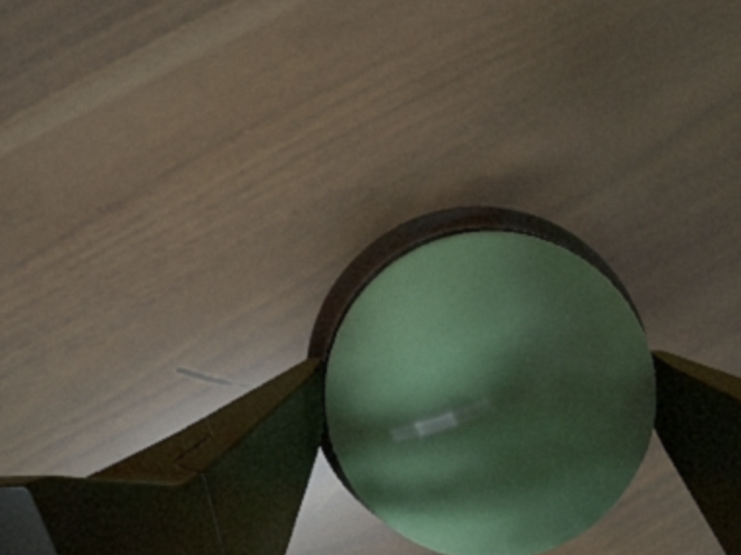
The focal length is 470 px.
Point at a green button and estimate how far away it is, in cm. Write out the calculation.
Position in the image: (444, 347)
Opposite edges: (323, 408), (651, 356)
Apparent size = √((651 - 323)² + (408 - 356)²) = 332 px
Actual size ≈ 6.8 cm
Depth = focal length × actual size / apparent size = 470 × 6.8 / 332 = 9.6 cm
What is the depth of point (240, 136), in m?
0.18
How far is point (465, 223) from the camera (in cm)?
11.7
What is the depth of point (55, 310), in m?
0.18
